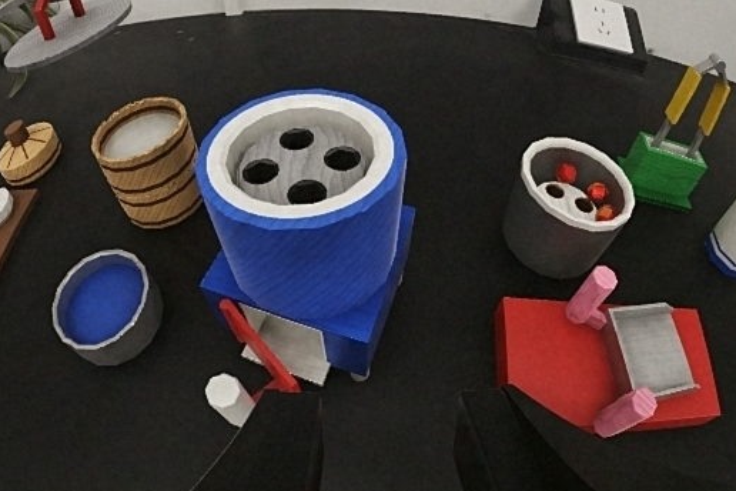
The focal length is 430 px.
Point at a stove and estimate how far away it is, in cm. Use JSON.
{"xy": [304, 267], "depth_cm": 16.1}
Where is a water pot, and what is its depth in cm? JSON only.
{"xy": [104, 331], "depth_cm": 23.3}
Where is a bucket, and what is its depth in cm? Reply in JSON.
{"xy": [569, 249], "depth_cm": 25.6}
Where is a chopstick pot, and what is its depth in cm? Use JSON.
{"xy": [725, 249], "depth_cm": 27.8}
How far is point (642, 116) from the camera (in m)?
0.418
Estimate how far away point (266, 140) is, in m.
0.182
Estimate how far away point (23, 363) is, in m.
0.236
